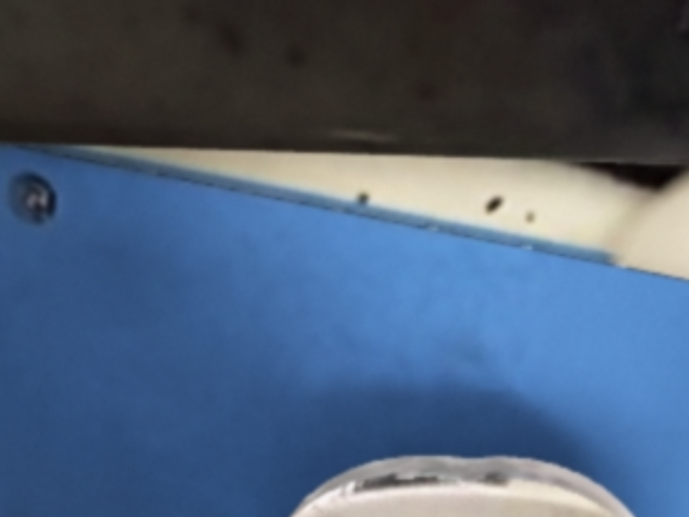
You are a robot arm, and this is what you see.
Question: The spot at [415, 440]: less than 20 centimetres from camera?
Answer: yes

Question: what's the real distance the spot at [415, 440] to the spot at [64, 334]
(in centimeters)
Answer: roughly 7.2 centimetres

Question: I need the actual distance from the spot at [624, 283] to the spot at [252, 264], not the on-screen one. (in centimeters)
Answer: roughly 7.1 centimetres

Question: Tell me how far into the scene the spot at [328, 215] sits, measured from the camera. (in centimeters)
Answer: roughly 13.3 centimetres

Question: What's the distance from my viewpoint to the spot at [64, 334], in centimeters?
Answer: roughly 14.9 centimetres

